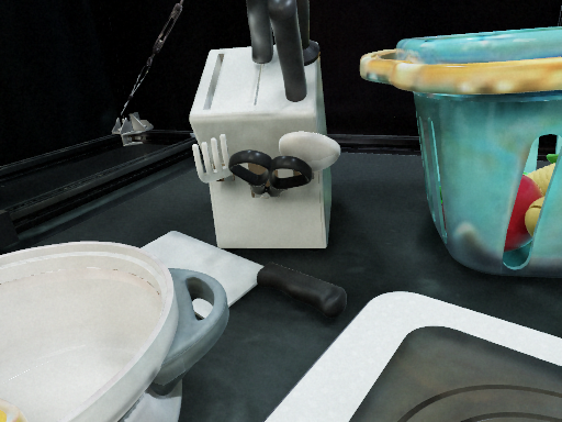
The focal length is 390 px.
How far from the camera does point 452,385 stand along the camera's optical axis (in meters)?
0.118

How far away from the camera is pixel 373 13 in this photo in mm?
448

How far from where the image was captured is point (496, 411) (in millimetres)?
109

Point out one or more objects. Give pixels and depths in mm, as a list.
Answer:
- toy spoon (302, 145): 190 mm
- toy scissors (269, 175): 207 mm
- toy fork (222, 170): 215 mm
- toy knife (296, 74): 197 mm

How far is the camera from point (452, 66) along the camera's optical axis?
157mm

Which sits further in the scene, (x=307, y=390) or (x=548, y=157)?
(x=548, y=157)

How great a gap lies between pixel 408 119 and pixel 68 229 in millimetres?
391

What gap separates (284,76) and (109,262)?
0.407 ft

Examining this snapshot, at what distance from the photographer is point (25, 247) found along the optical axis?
31.2cm

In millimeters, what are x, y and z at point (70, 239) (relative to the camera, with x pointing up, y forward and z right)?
(-23, 316, -172)

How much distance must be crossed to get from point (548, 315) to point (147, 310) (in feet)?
0.635

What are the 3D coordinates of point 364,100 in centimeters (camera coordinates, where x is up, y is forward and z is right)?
(14.0, 49.0, 10.6)

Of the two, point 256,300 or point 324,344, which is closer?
point 324,344

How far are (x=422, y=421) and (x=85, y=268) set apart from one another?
0.149m

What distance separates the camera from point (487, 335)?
0.137 meters

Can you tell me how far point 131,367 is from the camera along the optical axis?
10.2cm

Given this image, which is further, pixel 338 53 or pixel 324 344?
pixel 338 53

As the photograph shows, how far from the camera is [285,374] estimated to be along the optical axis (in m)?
0.171
